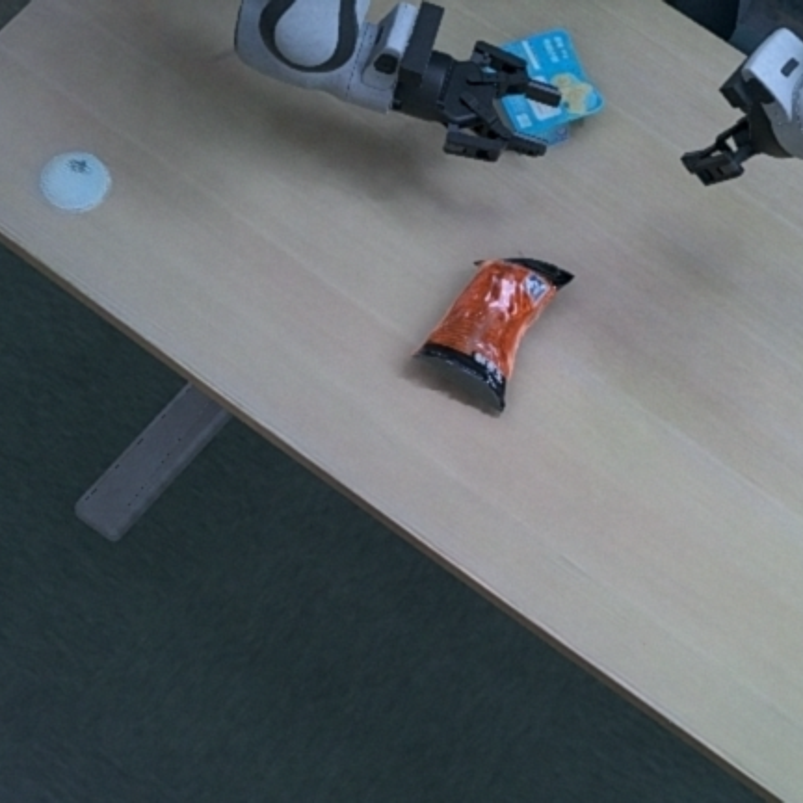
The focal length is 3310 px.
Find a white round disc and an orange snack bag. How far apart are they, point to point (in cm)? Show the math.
White round disc: at (84, 179), depth ~ 357.5 cm
Orange snack bag: at (473, 359), depth ~ 344.4 cm
Offset in the image plane ~ 46.9 cm
Depth offset = 357.5 - 344.4 = 13.1 cm
Total distance = sqrt(offset in the image plane**2 + depth offset**2) = sqrt(46.9**2 + 13.1**2) = 48.7 cm
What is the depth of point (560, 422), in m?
3.466
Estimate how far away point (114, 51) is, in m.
3.660
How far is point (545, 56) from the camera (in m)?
3.640
